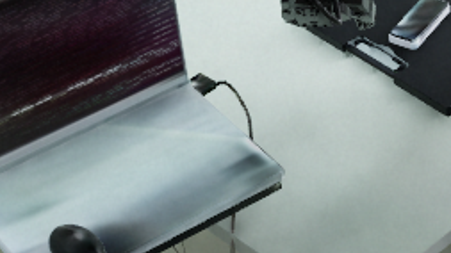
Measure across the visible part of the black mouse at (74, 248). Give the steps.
True size ≈ 6.8 cm
Endpoints: (49, 248), (105, 248)
Apparent size = 105 - 49 = 56 px
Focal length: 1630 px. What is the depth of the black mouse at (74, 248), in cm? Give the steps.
Distance = focal length · true size / apparent size = 1630 · 6.8 / 56 = 197.9 cm
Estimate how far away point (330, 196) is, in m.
2.24
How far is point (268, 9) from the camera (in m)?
2.60
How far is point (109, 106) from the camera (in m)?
2.17
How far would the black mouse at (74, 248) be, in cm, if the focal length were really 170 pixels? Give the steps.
Distance = focal length · true size / apparent size = 170 · 6.8 / 56 = 20.6 cm
